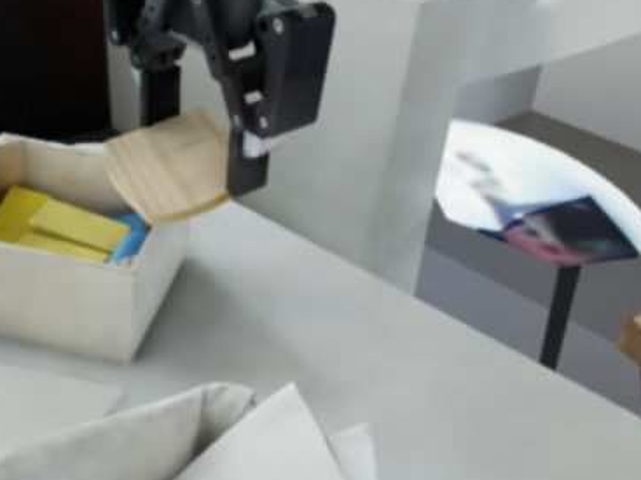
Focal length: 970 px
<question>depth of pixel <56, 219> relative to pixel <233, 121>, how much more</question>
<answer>157 mm</answer>
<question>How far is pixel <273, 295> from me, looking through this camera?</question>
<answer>624 mm</answer>
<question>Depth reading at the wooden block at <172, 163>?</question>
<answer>488 mm</answer>
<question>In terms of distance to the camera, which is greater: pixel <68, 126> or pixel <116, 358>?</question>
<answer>Pixel <68, 126></answer>
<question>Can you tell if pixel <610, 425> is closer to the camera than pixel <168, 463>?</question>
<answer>No</answer>
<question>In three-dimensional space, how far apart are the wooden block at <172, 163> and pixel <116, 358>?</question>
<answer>123 mm</answer>
